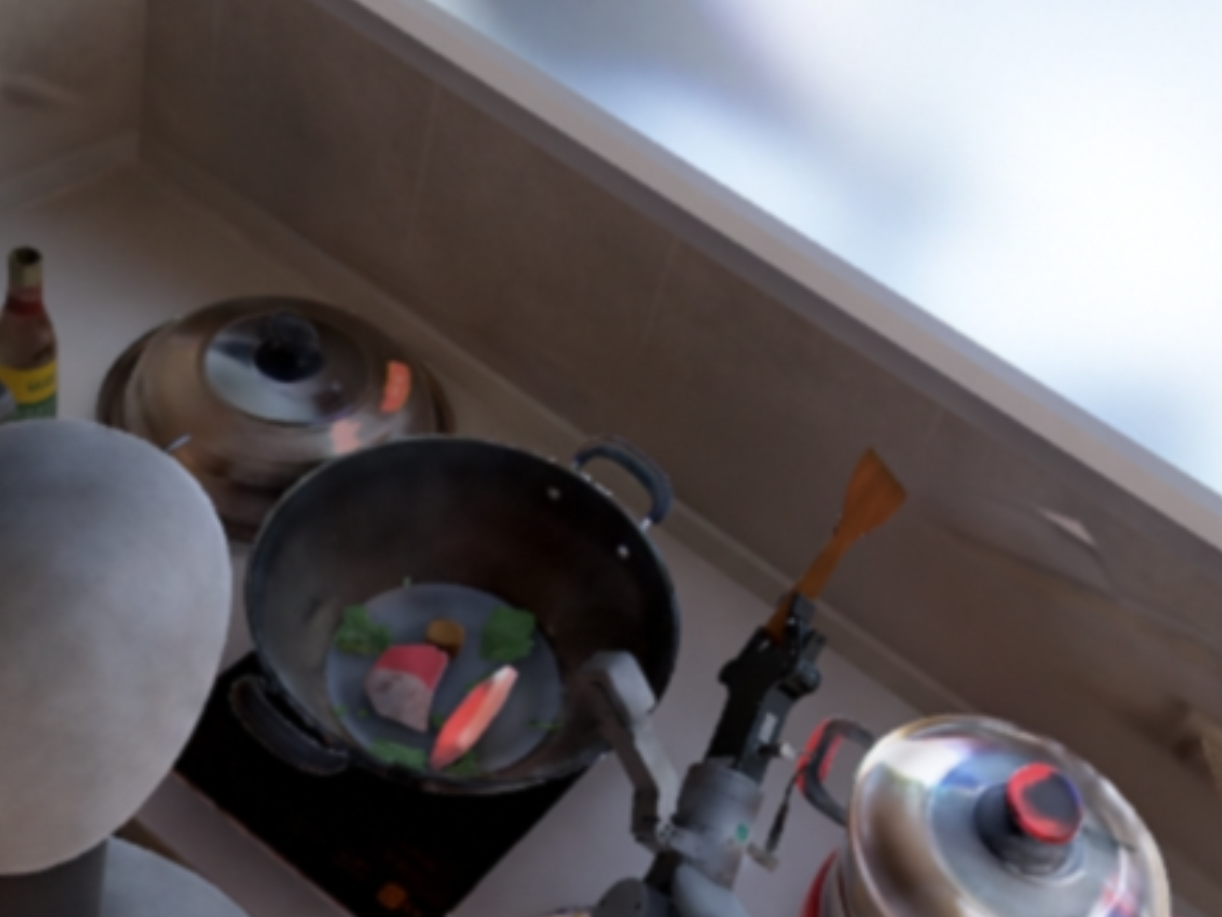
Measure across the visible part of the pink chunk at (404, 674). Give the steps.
Actual size ≈ 6.2 cm
Opposite edges: (391, 718), (413, 646)
Size in pixels = sqrt((413 - 391)^2 + (718 - 646)^2) = 75 px
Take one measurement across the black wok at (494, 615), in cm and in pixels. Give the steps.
Actual size ≈ 34.9 cm
Opposite edges: (246, 615), (678, 615)
Size in pixels = 678 - 246 = 432 px
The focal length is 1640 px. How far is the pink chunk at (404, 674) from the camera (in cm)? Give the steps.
Depth = focal length * actual size / size in pixels = 1640 * 6.2 / 75 = 135.6 cm
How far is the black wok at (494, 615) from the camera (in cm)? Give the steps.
Depth = focal length * actual size / size in pixels = 1640 * 34.9 / 432 = 132.5 cm
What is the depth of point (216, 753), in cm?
130.4
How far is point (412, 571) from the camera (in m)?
1.458
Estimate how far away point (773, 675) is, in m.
1.166
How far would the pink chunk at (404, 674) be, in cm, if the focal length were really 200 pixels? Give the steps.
Depth = focal length * actual size / size in pixels = 200 * 6.2 / 75 = 16.5 cm
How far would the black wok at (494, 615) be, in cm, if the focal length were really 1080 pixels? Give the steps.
Depth = focal length * actual size / size in pixels = 1080 * 34.9 / 432 = 87.2 cm
